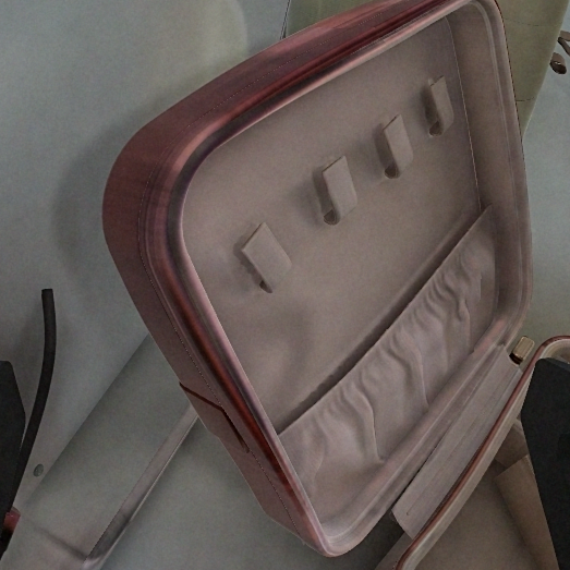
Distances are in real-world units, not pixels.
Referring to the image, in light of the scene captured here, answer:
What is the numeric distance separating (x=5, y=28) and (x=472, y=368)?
19.7 cm

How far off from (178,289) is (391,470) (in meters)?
0.13

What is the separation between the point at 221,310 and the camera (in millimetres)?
136

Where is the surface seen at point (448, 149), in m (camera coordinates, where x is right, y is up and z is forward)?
(0.058, 0.047, 0.193)

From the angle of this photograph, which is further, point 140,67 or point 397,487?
point 397,487

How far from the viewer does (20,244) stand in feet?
0.47

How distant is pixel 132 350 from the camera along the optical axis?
23.6cm

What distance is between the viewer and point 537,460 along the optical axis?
0.10 metres

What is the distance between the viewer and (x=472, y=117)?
19.6 centimetres

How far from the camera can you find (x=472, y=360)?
8.71 inches

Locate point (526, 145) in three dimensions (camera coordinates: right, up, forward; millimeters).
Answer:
(174, 98, 378)

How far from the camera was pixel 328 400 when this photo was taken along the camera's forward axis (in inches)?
6.57

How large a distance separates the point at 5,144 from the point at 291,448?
11.2 cm

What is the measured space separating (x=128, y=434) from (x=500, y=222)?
17.0 cm

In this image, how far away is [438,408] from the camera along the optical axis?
0.684ft

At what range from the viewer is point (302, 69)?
0.365 feet

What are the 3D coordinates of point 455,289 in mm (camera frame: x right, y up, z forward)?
(61, -2, 200)

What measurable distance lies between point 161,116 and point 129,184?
19mm

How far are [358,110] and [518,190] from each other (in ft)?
0.28
